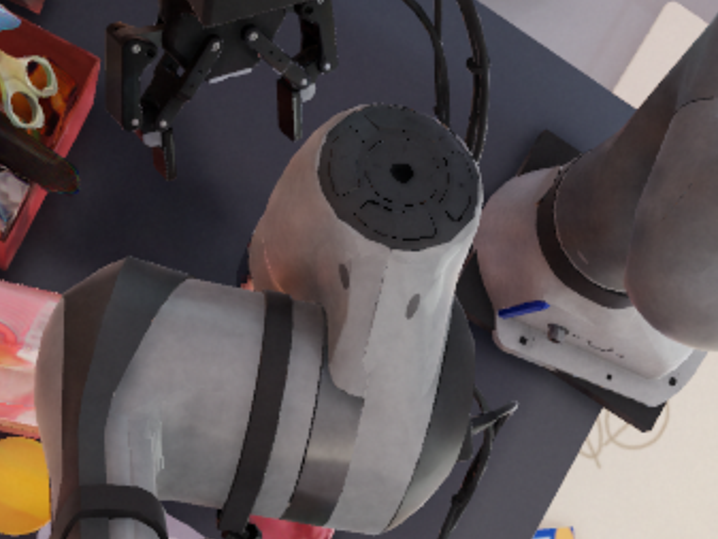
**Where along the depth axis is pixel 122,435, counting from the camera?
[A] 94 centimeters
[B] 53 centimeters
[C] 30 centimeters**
B

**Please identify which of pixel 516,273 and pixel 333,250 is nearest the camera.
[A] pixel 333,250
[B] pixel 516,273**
A

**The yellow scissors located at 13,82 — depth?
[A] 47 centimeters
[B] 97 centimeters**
B

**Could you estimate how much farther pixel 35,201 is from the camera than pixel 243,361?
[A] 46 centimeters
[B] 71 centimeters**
A

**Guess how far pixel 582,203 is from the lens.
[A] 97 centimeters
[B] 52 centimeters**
A

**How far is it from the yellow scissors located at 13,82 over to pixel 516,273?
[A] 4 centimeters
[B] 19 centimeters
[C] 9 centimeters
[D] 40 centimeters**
D

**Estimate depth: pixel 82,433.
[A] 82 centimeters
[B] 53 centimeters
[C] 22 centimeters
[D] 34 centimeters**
B

